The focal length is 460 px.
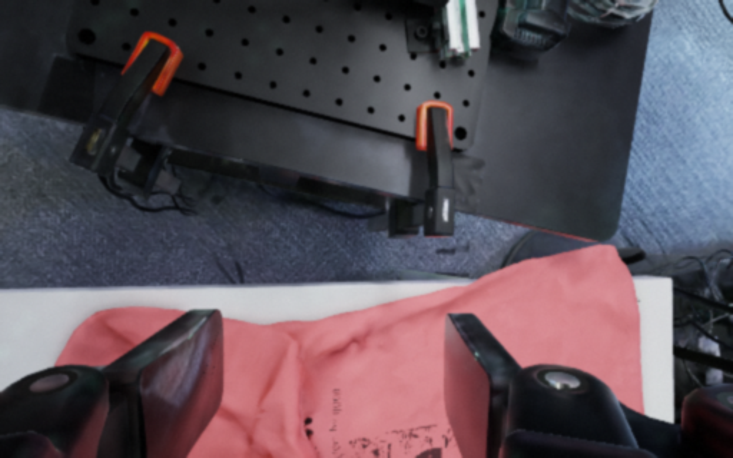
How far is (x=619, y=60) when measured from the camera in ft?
1.373

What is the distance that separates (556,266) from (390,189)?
0.195 m

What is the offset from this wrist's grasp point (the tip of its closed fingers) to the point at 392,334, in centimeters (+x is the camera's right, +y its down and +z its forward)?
(3.2, 6.6, 30.6)

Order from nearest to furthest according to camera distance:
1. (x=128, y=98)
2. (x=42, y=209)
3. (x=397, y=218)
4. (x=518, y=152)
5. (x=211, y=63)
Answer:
1. (x=128, y=98)
2. (x=211, y=63)
3. (x=518, y=152)
4. (x=397, y=218)
5. (x=42, y=209)

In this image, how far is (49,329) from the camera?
36.1cm

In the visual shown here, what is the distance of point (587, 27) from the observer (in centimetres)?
41.2

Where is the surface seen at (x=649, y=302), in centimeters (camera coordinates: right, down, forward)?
(29.2, 7.6, 47.1)

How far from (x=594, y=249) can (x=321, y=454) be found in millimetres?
328

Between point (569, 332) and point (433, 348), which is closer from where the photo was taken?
point (433, 348)

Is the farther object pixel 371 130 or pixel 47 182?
pixel 47 182

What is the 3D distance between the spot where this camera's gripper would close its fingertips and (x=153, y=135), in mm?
287

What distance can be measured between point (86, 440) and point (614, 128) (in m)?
0.463

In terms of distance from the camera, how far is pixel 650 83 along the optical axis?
1.340 meters

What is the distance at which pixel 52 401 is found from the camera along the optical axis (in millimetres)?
52

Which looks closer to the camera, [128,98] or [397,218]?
[128,98]

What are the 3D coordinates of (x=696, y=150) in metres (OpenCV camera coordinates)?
(0.990, -0.234, 1.368)

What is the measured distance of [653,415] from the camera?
0.470m

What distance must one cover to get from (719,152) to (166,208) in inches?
61.27

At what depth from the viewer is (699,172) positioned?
136.9cm

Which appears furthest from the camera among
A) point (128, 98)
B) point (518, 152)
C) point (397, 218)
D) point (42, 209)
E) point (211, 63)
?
point (42, 209)

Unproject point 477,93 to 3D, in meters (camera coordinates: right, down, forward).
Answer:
(0.091, -0.111, 0.374)

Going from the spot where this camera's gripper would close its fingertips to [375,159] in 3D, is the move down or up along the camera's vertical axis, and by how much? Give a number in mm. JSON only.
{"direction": "up", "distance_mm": 84}

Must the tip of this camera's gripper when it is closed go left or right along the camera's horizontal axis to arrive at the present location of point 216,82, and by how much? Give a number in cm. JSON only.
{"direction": "left", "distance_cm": 10.0}

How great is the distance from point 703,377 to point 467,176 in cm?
82.4

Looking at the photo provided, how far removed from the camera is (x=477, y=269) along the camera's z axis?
122.2 centimetres

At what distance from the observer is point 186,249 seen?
1.077 meters

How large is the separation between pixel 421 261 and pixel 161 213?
2.125 feet
